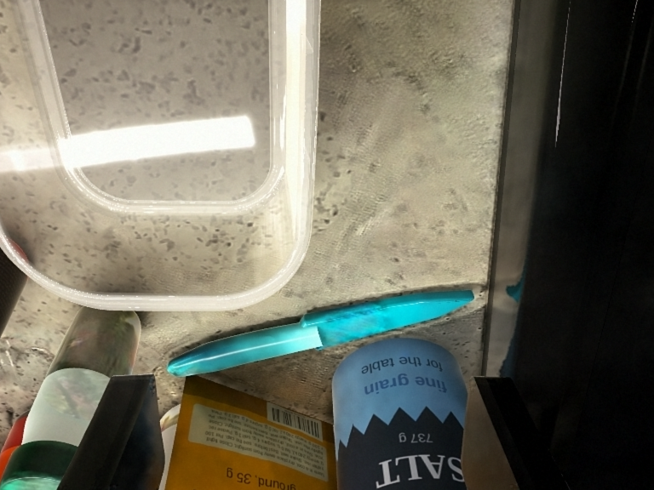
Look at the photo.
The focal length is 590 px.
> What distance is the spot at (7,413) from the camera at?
395 millimeters from the camera.
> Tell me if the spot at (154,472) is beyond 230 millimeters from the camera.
no
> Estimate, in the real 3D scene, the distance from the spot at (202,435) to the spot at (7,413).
Looks like 152 millimeters.
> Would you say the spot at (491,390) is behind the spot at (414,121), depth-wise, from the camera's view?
no
